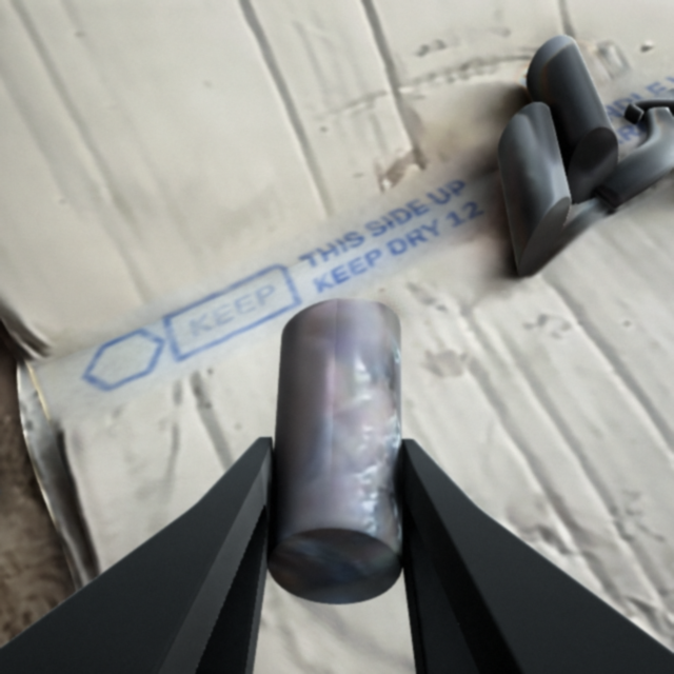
> What's the camera's distance to the short dark metal bar at 531,230 (millimetres)?
191
> depth of pixel 122,147
Report lengths in millimetres.
201
> What depth does the camera see the curved dark grey bracket at 634,177 at (millimetres)?
210
> Which of these is closer to the viewer: pixel 616,599 or pixel 205,138?
pixel 616,599
